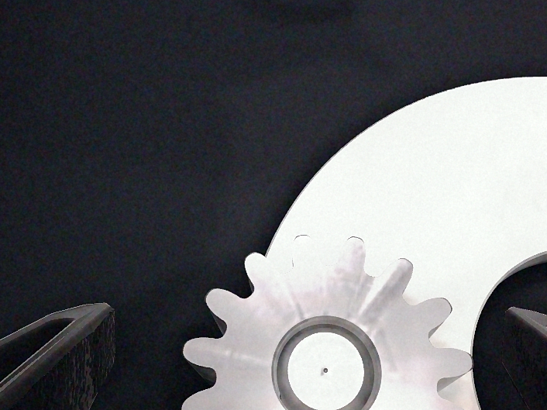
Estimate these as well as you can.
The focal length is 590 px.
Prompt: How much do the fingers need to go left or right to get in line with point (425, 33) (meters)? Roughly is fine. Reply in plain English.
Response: Laterally, point (425, 33) lies away from the gripper tips by 0.03 meters to the right.

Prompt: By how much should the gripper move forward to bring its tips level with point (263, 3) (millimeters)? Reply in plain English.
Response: Only counting the approach direction, point (263, 3) is forward of the fingertip plane by 78 millimeters.

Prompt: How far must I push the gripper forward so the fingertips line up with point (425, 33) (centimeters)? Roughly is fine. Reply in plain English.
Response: Counting only the direction the gripper points, point (425, 33) is ahead of the jaw tips by 7 centimeters.

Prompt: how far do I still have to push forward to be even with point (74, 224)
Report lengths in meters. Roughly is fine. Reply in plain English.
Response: Projected onto the approach axis, the distance from the fingertips to point (74, 224) comes to 0.04 meters.

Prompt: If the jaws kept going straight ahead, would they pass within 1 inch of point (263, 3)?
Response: no

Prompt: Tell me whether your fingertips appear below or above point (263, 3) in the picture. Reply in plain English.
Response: The fingertips appear below point (263, 3) in the picture.

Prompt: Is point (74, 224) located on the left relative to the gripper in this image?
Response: yes

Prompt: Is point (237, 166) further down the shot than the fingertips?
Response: No.

